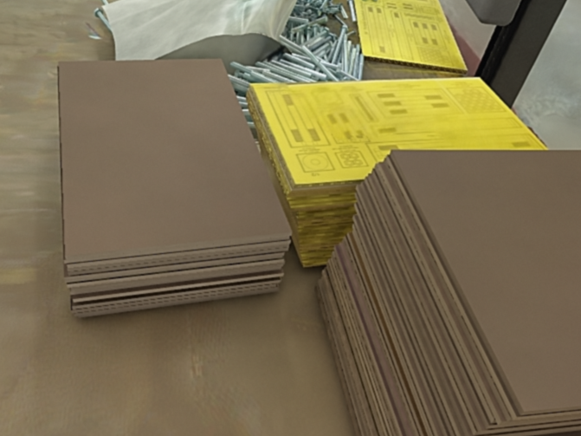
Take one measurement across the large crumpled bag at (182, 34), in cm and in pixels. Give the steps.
True span ≈ 33.8 cm
Edges: (115, 52), (294, 6)
Span in pixels = sqrt((294 - 115)^2 + (52 - 6)^2) = 185 px
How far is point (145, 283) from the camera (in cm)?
62.1
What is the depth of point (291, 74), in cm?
96.6
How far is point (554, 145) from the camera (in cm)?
236.3
